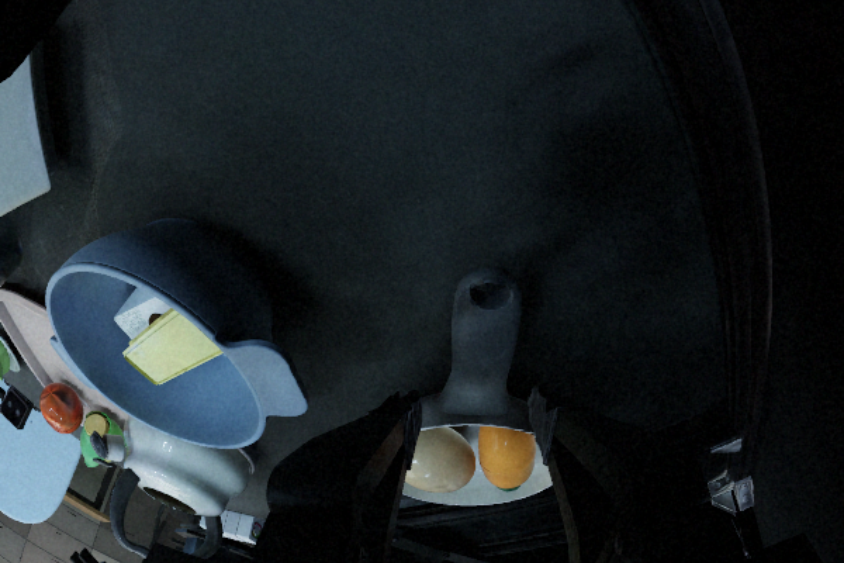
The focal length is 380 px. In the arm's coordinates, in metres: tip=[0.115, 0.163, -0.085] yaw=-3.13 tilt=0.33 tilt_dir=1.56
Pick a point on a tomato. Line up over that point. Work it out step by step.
Tomato: at (66, 420)
Spot straight below the gripper: (475, 388)
Error right in the image ≈ -0.374 m
Error up in the image ≈ -0.094 m
Image right, in the arm's axes = (cos(yaw), sin(yaw)) = (cos(-3.13), sin(-3.13)) = (-1.000, -0.012)
Image up, in the arm's axes = (-sin(yaw), cos(yaw)) = (0.012, -1.000)
Move = error right × image right + error up × image up = -0.374 × (-1.000, -0.012) + (-0.094) × (0.012, -1.000) = (0.373, 0.098) m
New position = tip + move = (0.115, 0.163) + (0.373, 0.098) = (0.488, 0.261) m
Length of the move = √(0.373² + 0.098²) = 0.386 m
Lined up before the move (within 0.02 m)? 0.386 ≥ 0.02, so no
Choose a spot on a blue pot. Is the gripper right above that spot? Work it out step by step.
Blue pot: at (204, 415)
Spot straight below the gripper: (475, 388)
Error right in the image ≈ -0.146 m
Error up in the image ≈ -0.036 m
Image right, in the arm's axes = (cos(yaw), sin(yaw)) = (cos(-3.13), sin(-3.13)) = (-1.000, -0.012)
Image up, in the arm's axes = (-sin(yaw), cos(yaw)) = (0.012, -1.000)
Move = error right × image right + error up × image up = -0.146 × (-1.000, -0.012) + (-0.036) × (0.012, -1.000) = (0.146, 0.038) m
New position = tip + move = (0.115, 0.163) + (0.146, 0.038) = (0.261, 0.201) m
Length of the move = √(0.146² + 0.038²) = 0.151 m
Lined up (within 0.02 m)? 0.151 ≥ 0.02, so no
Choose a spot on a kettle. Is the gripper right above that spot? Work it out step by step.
Kettle: at (172, 465)
Spot straight below the gripper: (475, 388)
Error right in the image ≈ -0.209 m
Error up in the image ≈ -0.095 m
Image right, in the arm's axes = (cos(yaw), sin(yaw)) = (cos(-3.13), sin(-3.13)) = (-1.000, -0.012)
Image up, in the arm's axes = (-sin(yaw), cos(yaw)) = (0.012, -1.000)
Move = error right × image right + error up × image up = -0.209 × (-1.000, -0.012) + (-0.095) × (0.012, -1.000) = (0.208, 0.098) m
New position = tip + move = (0.115, 0.163) + (0.208, 0.098) = (0.323, 0.261) m
Length of the move = √(0.208² + 0.098²) = 0.230 m
Lined up (within 0.02 m)? 0.230 ≥ 0.02, so no
